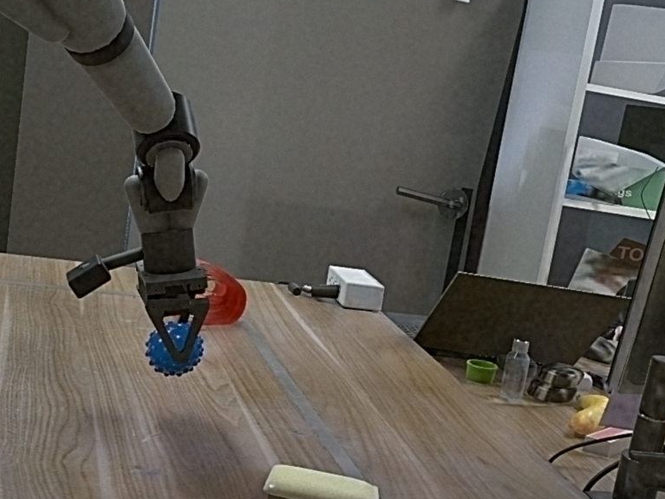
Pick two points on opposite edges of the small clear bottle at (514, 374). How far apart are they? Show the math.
Actual size ≈ 9.6 cm
Edges: (509, 402), (522, 338)
Apparent size = √((522 − 509)² + (402 − 338)²) = 65 px
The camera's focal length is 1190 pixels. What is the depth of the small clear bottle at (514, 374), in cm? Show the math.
Distance from the camera = focal length × actual size / apparent size = 1190 × 9.6 / 65 = 175.8 cm
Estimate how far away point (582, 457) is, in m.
1.548
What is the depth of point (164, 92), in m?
1.130
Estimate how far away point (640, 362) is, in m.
1.388
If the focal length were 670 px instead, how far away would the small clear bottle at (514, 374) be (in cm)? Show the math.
Distance from the camera = focal length × actual size / apparent size = 670 × 9.6 / 65 = 99.0 cm
